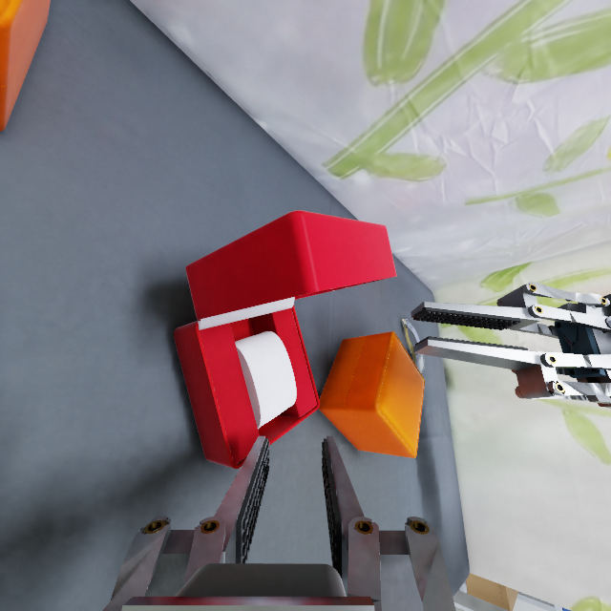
Q: At what distance from the camera does the spot at (387,310) appear in cm?
A: 49.2
Q: I'd like the distance from the camera to the white watch cushion at pixel (275,363). Measure in cm.
A: 21.8
Q: Let me know the depth of the orange box at pixel (366,368). Measure in cm.
A: 30.0
Q: I want to know how far the red watch box at pixel (275,251) is from the camera. Measure in cm.
A: 12.6
Q: Which of the spot at (147,570) or the spot at (23,337) is the shorter distance from the camera?
A: spot at (147,570)
Q: Let me know the depth of the spot at (236,26). Measure in cm.
A: 23.9
Q: From the camera, how far is the spot at (86,528) in cm?
A: 15.0
